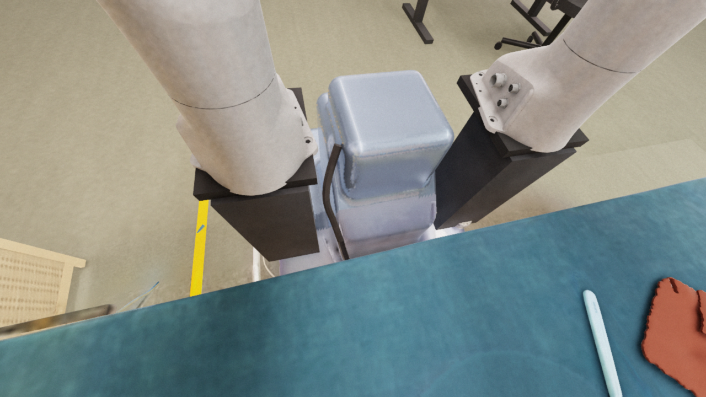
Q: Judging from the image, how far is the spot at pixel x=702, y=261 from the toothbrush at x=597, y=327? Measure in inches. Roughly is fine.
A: 9
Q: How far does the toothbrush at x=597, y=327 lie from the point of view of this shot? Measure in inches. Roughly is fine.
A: 12
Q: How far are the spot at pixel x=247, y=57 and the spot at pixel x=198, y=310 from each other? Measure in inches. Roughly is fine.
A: 11
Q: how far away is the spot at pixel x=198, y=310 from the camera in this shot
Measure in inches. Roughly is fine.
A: 11
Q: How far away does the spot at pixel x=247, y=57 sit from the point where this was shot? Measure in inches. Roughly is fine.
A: 8
